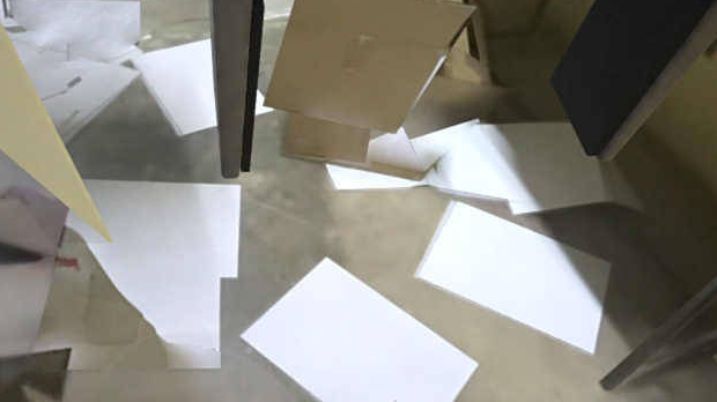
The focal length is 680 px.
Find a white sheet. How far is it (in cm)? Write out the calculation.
Position in the image: (504, 265)
Opposite edges: (438, 237), (603, 309)
Size in the image = sqrt((603 - 438)^2 + (309 - 237)^2) = 180 px
Real size ≈ 35.1 cm
Distance from the camera = focal length * real size / size in the image = 680 * 35.1 / 180 = 132.6 cm
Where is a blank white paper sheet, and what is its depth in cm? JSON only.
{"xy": [348, 340], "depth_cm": 125.6}
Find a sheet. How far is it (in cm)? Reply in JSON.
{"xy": [468, 166], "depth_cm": 163.2}
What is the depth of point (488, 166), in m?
1.64
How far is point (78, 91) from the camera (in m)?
1.70
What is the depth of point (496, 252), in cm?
144.5
